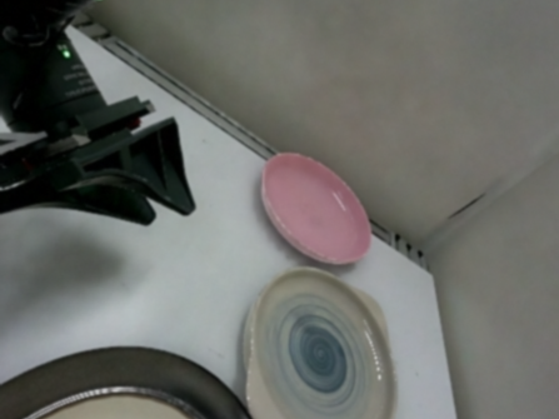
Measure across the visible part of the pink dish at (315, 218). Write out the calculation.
Actual size ≈ 19.8 cm
Edges: (266, 162), (362, 258)
Size in the image = √((362 − 266)² + (258 − 162)²) = 136 px
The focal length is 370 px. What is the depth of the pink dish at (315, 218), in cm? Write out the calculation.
Distance from the camera = focal length × actual size ÷ size in the image = 370 × 19.8 ÷ 136 = 53.9 cm
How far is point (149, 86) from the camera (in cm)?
53.4
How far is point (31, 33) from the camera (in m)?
0.221
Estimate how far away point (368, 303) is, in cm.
46.1
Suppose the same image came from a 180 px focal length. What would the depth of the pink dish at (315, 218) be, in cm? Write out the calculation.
Distance from the camera = focal length × actual size ÷ size in the image = 180 × 19.8 ÷ 136 = 26.2 cm
